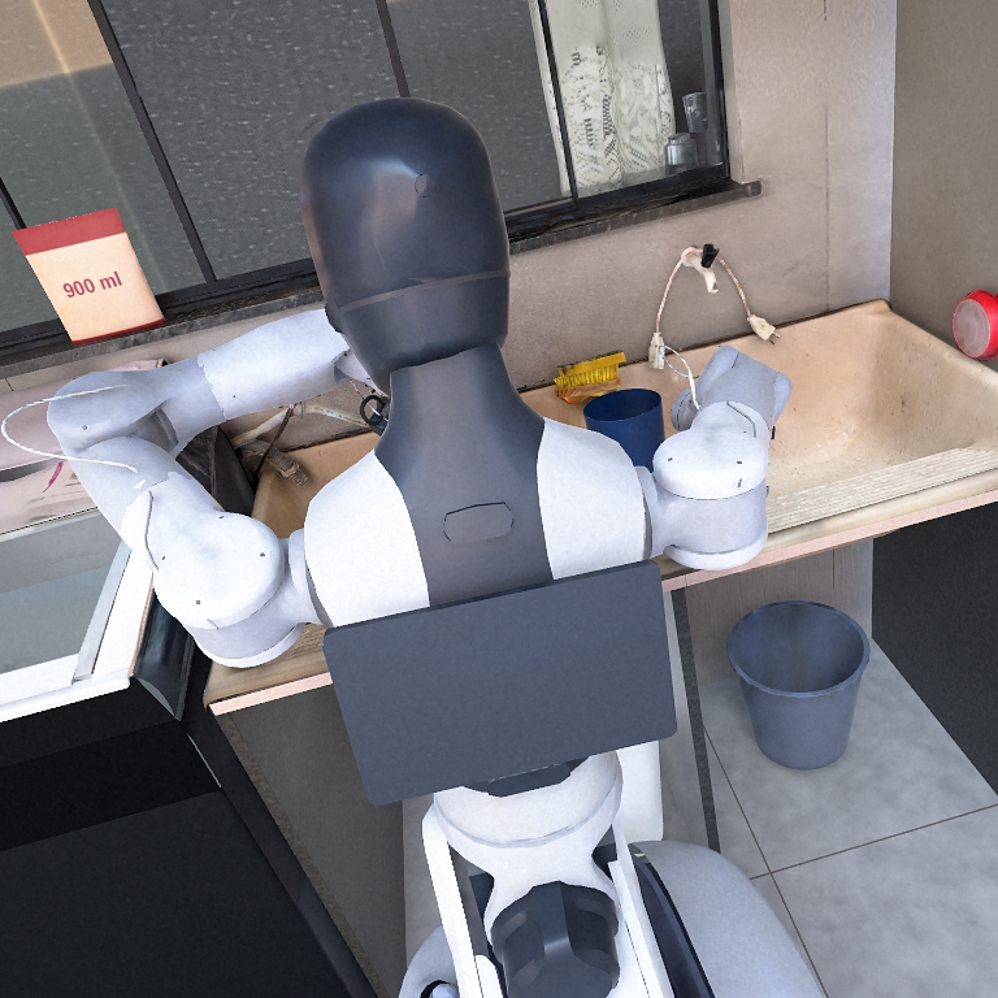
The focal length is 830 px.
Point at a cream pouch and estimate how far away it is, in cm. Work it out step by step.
Position in the image: (90, 304)
Edges: (46, 294), (136, 255)
Size in pixels = sqrt((136 - 46)^2 + (294 - 255)^2) = 98 px
Real size: about 16.0 cm
Distance from the camera = focal length * real size / size in pixels = 830 * 16.0 / 98 = 135.5 cm
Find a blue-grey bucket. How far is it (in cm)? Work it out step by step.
Position in the image: (786, 702)
Edges: (771, 760), (810, 601)
Size in pixels = sqrt((810 - 771)^2 + (760 - 601)^2) = 164 px
Real size: about 36.0 cm
Distance from the camera = focal length * real size / size in pixels = 830 * 36.0 / 164 = 182.2 cm
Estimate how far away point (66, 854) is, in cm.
106.5
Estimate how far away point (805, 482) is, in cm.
165.7
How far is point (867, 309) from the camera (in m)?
1.612
